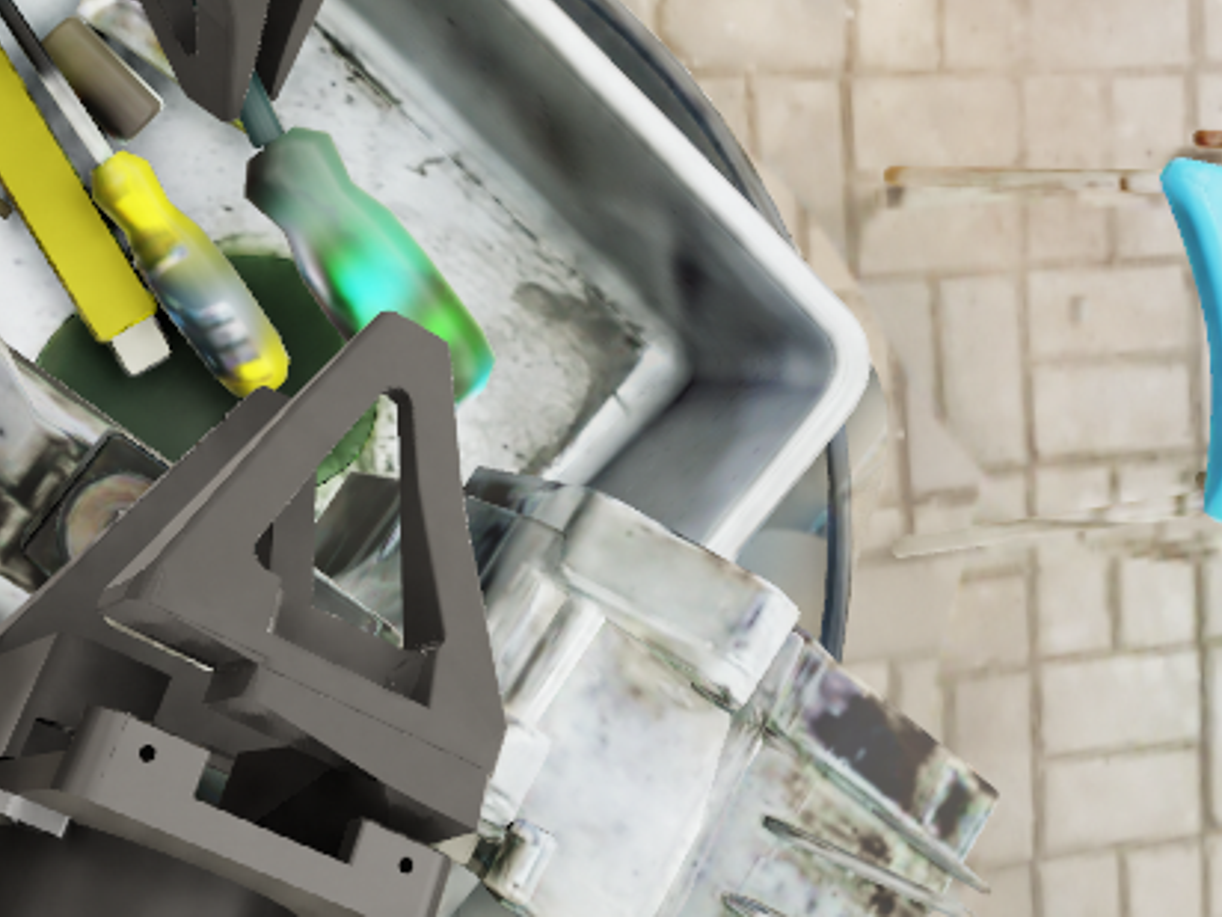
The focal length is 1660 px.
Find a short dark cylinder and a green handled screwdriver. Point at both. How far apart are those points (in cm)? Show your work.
Short dark cylinder: at (120, 120), depth ~ 60.7 cm
Green handled screwdriver: at (330, 256), depth ~ 32.5 cm
Gap across the image ~ 12.1 cm
Depth gap = 60.7 - 32.5 = 28.2 cm
Straight-line distance = sqrt(gap across the image**2 + depth gap**2) = sqrt(12.1**2 + 28.2**2) = 30.7 cm
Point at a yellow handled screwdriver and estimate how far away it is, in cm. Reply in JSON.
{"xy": [129, 185], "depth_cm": 60.0}
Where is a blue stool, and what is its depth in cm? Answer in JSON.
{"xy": [1211, 206], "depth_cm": 128.3}
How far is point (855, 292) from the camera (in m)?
1.66
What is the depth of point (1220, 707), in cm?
178.1
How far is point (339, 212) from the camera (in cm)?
32.5
